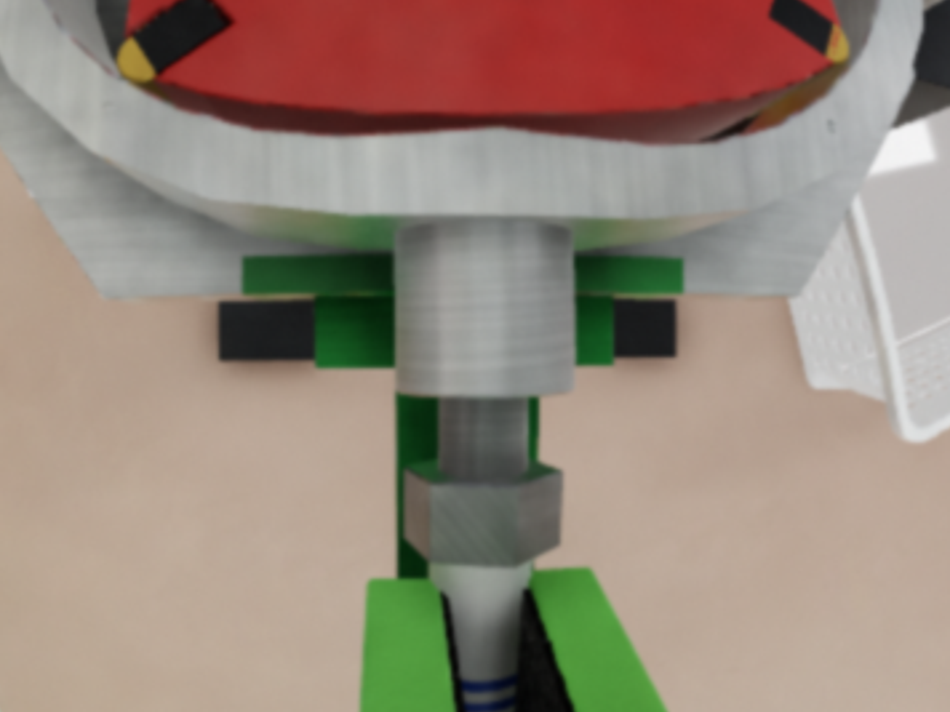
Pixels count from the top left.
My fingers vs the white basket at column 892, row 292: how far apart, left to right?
22.4 cm to the right
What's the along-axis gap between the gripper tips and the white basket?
18.7 cm
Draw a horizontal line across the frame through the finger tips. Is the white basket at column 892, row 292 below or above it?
Above
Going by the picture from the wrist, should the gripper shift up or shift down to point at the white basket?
Up
